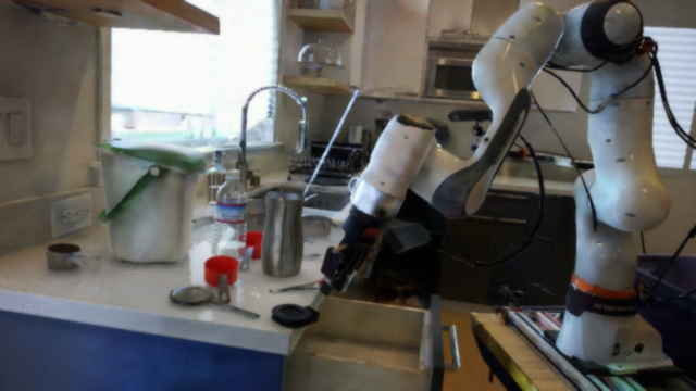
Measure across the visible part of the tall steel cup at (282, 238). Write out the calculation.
Physical size ≈ 15.8 cm
Edges: (281, 277), (284, 198)
Size in the image = √((284 - 281)² + (277 - 198)²) = 79 px
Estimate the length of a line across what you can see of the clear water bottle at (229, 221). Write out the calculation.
Physical size ≈ 6.0 cm
Edges: (216, 221), (246, 221)
Size in the image = 246 - 216 = 30 px
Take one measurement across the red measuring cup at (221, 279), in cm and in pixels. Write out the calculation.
Physical size ≈ 5.7 cm
Edges: (204, 279), (236, 279)
Size in the image = 236 - 204 = 32 px
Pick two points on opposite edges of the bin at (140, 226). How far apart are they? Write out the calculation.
Physical size ≈ 24.6 cm
Edges: (138, 264), (150, 142)
Size in the image = √((150 - 138)² + (264 - 142)²) = 123 px
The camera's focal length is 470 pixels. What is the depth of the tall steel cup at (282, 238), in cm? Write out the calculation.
Depth = focal length × physical size / size in the image = 470 × 15.8 / 79 = 94.0 cm
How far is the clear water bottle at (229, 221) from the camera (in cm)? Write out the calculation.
Depth = focal length × physical size / size in the image = 470 × 6.0 / 30 = 94.0 cm
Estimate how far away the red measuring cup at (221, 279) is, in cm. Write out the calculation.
Depth = focal length × physical size / size in the image = 470 × 5.7 / 32 = 83.7 cm
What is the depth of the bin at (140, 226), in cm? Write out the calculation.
Depth = focal length × physical size / size in the image = 470 × 24.6 / 123 = 94.0 cm
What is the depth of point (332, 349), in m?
0.982
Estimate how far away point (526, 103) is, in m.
0.813
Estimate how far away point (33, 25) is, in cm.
96.5
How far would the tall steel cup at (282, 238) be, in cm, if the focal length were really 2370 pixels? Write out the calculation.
Depth = focal length × physical size / size in the image = 2370 × 15.8 / 79 = 474.0 cm
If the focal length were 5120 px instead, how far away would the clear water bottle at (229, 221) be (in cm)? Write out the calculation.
Depth = focal length × physical size / size in the image = 5120 × 6.0 / 30 = 1024.0 cm
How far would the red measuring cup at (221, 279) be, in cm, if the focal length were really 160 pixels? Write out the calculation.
Depth = focal length × physical size / size in the image = 160 × 5.7 / 32 = 28.5 cm
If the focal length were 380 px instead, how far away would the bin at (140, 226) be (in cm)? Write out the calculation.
Depth = focal length × physical size / size in the image = 380 × 24.6 / 123 = 76.0 cm
